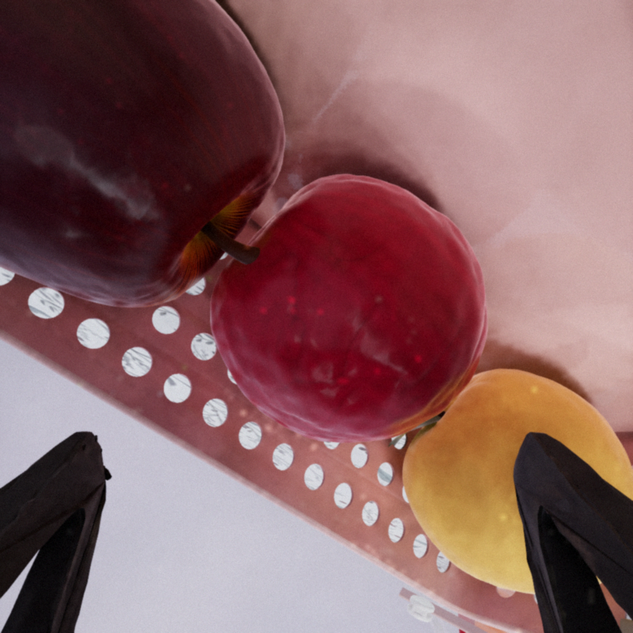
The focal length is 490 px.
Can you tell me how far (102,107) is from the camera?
0.262ft

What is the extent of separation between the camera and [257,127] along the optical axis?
0.099 metres

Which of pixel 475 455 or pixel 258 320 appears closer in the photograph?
pixel 258 320

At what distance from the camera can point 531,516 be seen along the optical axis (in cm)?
10.0

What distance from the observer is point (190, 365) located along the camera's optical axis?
158mm

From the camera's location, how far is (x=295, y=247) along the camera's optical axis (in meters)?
0.106

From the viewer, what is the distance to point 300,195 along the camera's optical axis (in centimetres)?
11.9

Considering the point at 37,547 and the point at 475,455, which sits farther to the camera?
the point at 475,455

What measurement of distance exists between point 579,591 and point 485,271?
9.1 cm

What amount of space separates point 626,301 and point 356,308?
9.1 cm

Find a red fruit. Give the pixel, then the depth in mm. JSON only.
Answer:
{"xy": [366, 276], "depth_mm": 100}

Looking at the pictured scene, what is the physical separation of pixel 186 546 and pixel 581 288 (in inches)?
19.65

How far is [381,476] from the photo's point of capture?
394 mm

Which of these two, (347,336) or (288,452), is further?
(288,452)

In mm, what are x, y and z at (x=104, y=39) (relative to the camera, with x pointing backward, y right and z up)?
(-80, -34, 45)

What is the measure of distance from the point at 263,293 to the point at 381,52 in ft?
0.199

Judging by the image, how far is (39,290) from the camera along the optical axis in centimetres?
36.0

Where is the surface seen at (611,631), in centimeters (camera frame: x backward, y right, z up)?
(-8.7, 5.2, -5.6)
